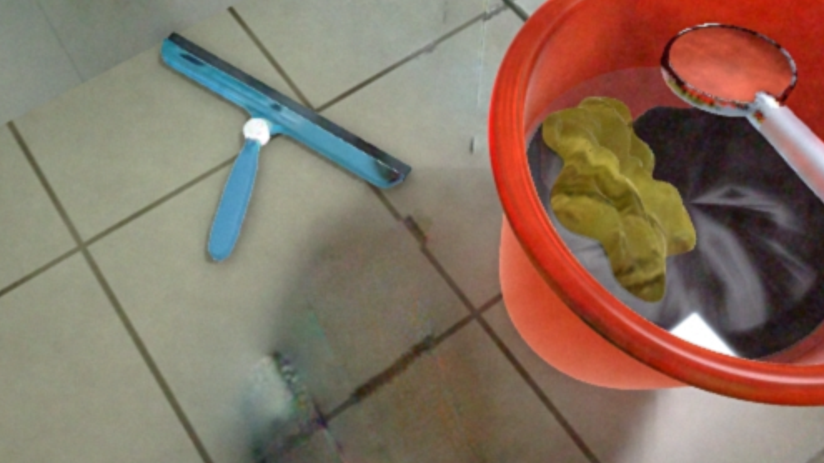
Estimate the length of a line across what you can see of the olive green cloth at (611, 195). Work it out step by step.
Physical size ~ 16.0 cm
Edge pixels: (560, 110), (665, 285)
Apparent size = sqrt((665 - 560)**2 + (285 - 110)**2) = 204 px
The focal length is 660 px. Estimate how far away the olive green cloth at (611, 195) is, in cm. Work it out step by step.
Depth = focal length * physical size / apparent size = 660 * 16.0 / 204 = 51.8 cm
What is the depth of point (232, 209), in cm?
70.9
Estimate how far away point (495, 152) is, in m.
0.430
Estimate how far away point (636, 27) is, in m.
0.530
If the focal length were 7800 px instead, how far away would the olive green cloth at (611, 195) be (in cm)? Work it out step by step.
Depth = focal length * physical size / apparent size = 7800 * 16.0 / 204 = 611.8 cm
